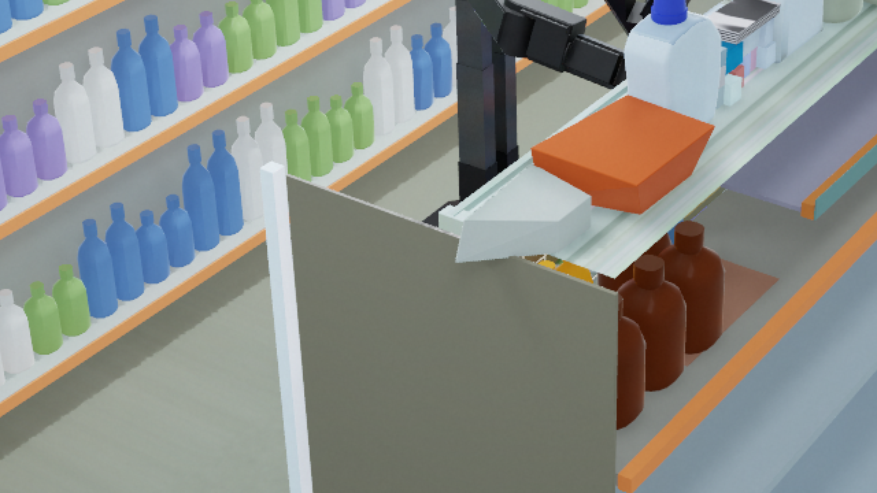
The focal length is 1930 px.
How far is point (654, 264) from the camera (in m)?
3.192
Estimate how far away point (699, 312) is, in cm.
329.8
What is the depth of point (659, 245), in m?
3.386
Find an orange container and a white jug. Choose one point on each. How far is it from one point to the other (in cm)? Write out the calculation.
Orange container: pixel (607, 162), depth ≈ 300.7 cm
White jug: pixel (668, 34), depth ≈ 313.1 cm
Gap in the image plane ≈ 23.2 cm
Depth gap = 313.1 − 300.7 = 12.4 cm
Total distance = √(gap in the image plane² + depth gap²) = √(23.2² + 12.4²) = 26.3 cm
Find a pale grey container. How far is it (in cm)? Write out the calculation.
Pixel: (521, 204)
Edge pixels: (493, 194), (544, 254)
Size in pixels = √((544 − 493)² + (254 − 194)²) = 79 px
Physical size ≈ 12.3 cm
Depth = focal length × physical size / size in pixels = 1930 × 12.3 / 79 = 300.5 cm
